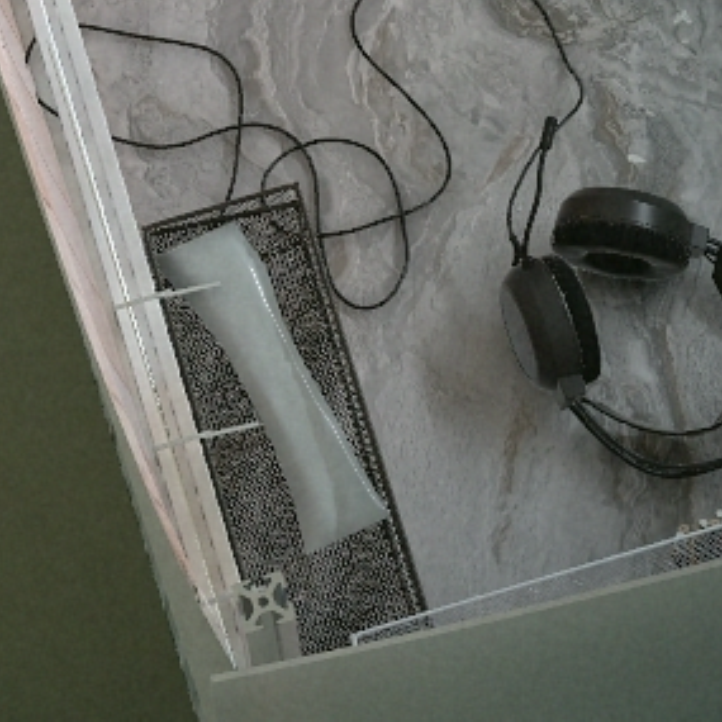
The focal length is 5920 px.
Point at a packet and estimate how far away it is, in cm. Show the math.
Location: (323, 502)
Edge pixels: (196, 238), (349, 534)
Span in the image = √((349 - 196)² + (534 - 238)²) = 333 px
Actual span ≈ 23.2 cm
Depth = focal length · actual span / span in the image = 5920 · 23.2 / 333 = 412.4 cm
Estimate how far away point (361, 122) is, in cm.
443.4
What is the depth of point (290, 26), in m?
4.467
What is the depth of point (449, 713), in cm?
350.3
